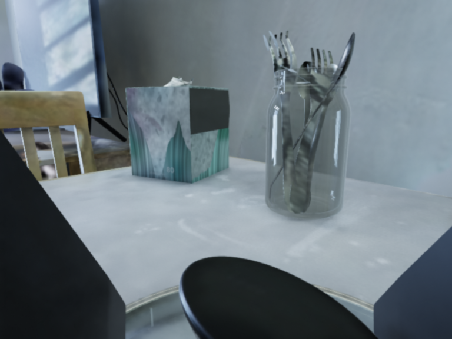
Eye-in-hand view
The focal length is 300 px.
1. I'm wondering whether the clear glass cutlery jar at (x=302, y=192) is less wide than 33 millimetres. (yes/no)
No
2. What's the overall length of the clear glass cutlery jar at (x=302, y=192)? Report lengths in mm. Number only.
135
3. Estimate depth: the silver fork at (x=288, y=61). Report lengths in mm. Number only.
307
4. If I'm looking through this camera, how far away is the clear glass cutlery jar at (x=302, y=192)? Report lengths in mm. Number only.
274
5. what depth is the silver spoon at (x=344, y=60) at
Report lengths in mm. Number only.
277
